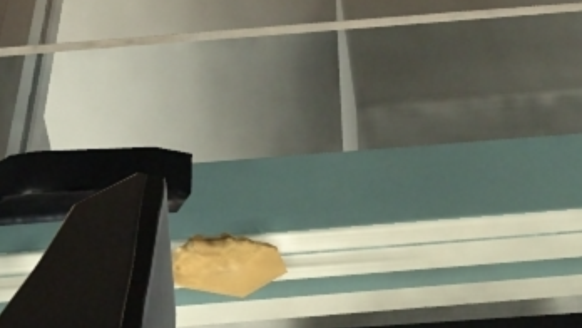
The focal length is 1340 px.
Q1. Say which is nearer to the lens: pixel (564,81) or pixel (465,327).
A1. Pixel (465,327).

Q2. What's the camera's distance to pixel (427,66)? Say it as you would aloud.
A2. Sixty-three centimetres.

Q3. Pixel (82,59) and pixel (208,71): distance? Say it as you would aloud.
A3. Seven centimetres.

Q4. For this image, is the camera closer to pixel (146,246) or not, when compared with pixel (82,59)?
A4. Yes.

Q5. Give me the depth of pixel (134,241). Say it as you would aloud.
A5. Fifteen centimetres.

Q6. What's the distance to pixel (208,71) from the camera position? Say it as you would aloud.
A6. Seventy-seven centimetres.

Q7. If I drew a straight line from pixel (427,66) to pixel (134,241), how long would it be? Say it as you would aloud.
A7. Forty-nine centimetres.

